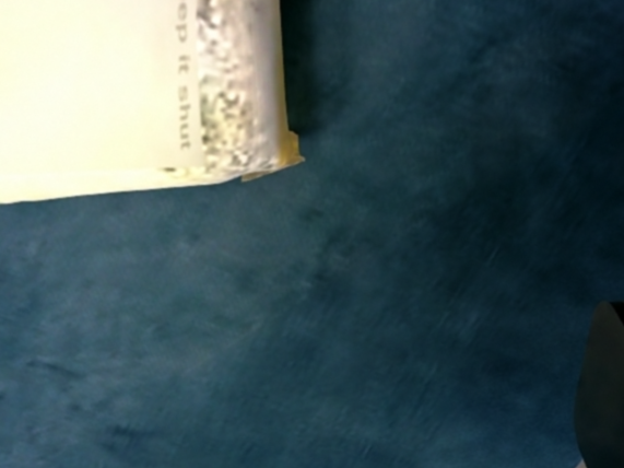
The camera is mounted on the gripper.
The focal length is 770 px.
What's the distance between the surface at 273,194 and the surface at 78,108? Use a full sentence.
Going straight from the surface at 273,194 to the surface at 78,108 covers 8.7 cm.
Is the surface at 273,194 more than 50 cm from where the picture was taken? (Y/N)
N
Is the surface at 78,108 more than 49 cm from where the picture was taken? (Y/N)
N
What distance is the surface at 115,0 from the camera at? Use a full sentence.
The surface at 115,0 is at a depth of 19.1 cm.
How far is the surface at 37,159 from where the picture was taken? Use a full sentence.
The image puts the surface at 37,159 at a depth of 21.0 cm.
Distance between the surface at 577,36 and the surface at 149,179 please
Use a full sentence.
The distance of the surface at 577,36 from the surface at 149,179 is about 14.1 cm.
